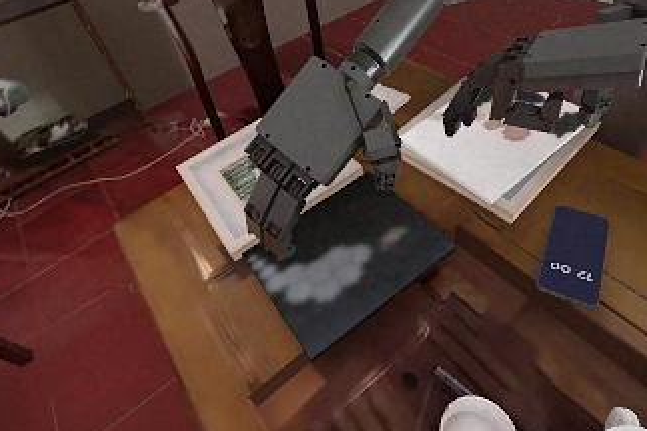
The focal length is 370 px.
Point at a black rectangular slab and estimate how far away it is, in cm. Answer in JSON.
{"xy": [353, 249], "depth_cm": 55.0}
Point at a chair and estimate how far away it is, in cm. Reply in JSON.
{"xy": [243, 31], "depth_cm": 95.6}
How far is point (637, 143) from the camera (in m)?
0.638
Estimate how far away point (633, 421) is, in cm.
35.4
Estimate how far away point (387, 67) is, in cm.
38.0
